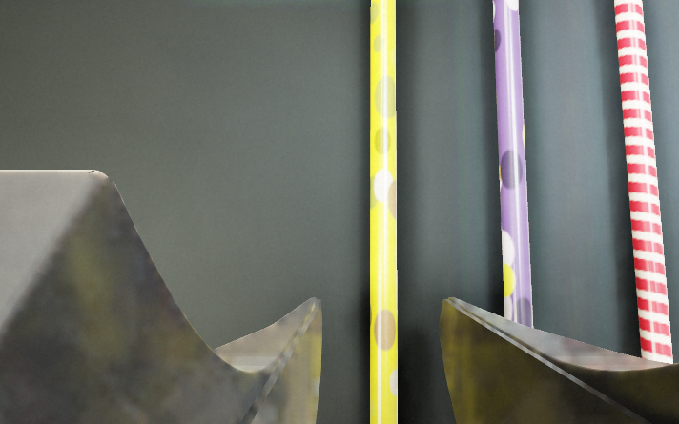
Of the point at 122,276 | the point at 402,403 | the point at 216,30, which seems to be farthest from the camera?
the point at 216,30

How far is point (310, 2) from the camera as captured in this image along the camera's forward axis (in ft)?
0.554

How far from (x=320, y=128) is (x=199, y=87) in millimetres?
38

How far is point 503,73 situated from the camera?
0.497 feet

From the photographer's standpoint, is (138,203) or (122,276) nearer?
(122,276)

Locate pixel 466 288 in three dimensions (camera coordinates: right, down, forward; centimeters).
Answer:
(3.5, 2.1, 15.2)

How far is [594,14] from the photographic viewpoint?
0.166 m

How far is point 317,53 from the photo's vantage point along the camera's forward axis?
16.5 cm

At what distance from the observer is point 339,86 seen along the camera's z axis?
0.163m

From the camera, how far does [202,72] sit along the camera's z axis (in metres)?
0.164

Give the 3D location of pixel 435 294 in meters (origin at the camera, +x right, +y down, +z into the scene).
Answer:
(0.026, 0.023, 0.152)

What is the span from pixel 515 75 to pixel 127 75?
0.112m

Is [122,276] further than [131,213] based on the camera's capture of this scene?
No

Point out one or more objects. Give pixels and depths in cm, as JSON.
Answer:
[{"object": "violet pencil", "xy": [514, 207], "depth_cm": 14.4}, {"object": "red striped pencil", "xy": [630, 61], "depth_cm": 15.1}, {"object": "yellow pencil", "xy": [386, 349], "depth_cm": 13.8}]

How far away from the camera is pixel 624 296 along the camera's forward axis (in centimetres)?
15.1

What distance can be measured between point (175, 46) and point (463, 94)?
8.7cm

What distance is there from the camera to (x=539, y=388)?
0.072 metres
